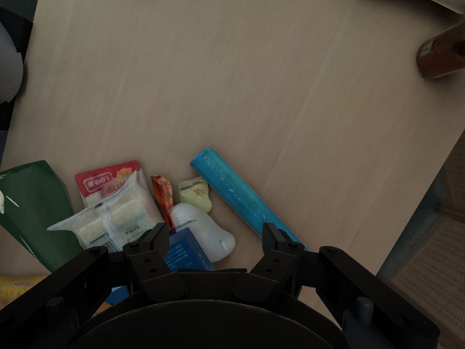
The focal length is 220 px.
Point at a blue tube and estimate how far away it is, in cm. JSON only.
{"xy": [212, 173], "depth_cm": 34.0}
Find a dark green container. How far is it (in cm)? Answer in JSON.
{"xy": [28, 193], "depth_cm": 31.1}
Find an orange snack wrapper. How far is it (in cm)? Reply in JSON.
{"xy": [166, 204], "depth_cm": 36.1}
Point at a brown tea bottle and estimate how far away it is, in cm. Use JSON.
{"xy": [453, 51], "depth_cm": 30.2}
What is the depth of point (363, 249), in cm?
41.6
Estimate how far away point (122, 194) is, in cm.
36.4
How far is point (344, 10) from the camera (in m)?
0.338
